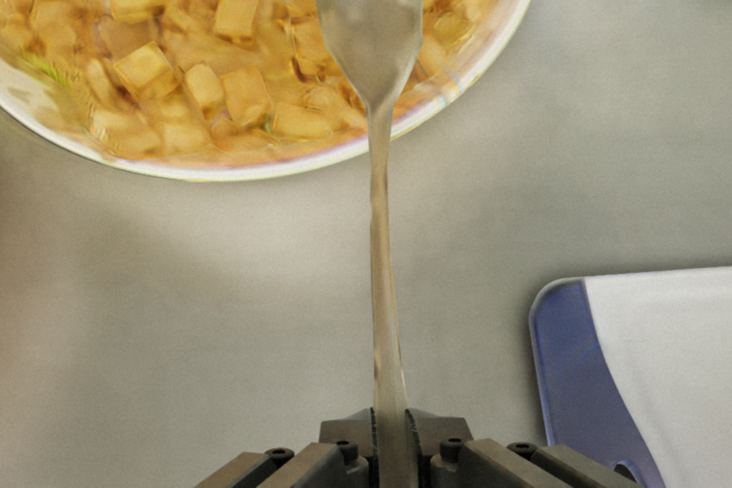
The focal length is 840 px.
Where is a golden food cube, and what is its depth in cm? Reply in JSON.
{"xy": [140, 67], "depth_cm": 32.3}
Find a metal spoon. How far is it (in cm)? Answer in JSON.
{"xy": [380, 48], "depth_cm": 29.0}
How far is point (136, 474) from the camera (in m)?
0.31
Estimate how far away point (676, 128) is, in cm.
35.4
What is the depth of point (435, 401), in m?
0.31
